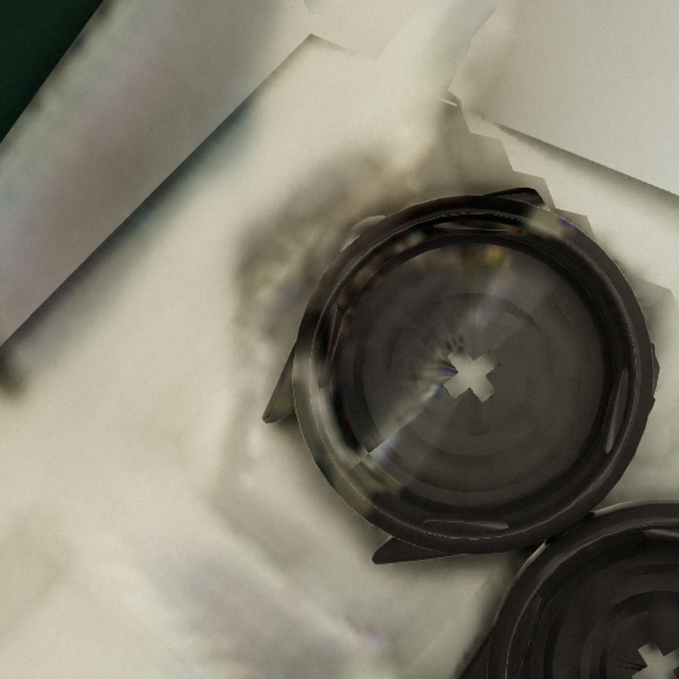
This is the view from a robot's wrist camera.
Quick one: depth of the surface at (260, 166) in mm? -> ~226 millimeters.
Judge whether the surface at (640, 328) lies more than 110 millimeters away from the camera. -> Yes.
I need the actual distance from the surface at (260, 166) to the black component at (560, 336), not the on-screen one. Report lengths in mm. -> ~45 millimeters.
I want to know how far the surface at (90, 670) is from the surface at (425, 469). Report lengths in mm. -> ~54 millimeters.
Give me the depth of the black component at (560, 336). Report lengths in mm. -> ~228 millimeters.
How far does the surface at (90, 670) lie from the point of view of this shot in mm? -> ~237 millimeters.
